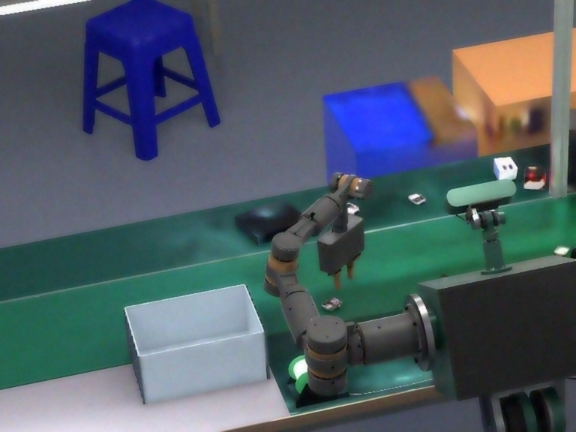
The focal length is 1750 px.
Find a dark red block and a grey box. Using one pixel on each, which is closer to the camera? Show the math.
Dark red block: pixel (533, 179), depth ≈ 480.0 cm
Grey box: pixel (183, 352), depth ≈ 407.3 cm
Compare the depths: 407.3 < 480.0
Closer to the camera: grey box
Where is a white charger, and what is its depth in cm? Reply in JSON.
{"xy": [505, 169], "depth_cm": 484.3}
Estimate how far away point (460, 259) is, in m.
4.557
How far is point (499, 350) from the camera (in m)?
3.664
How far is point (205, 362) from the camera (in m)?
4.103
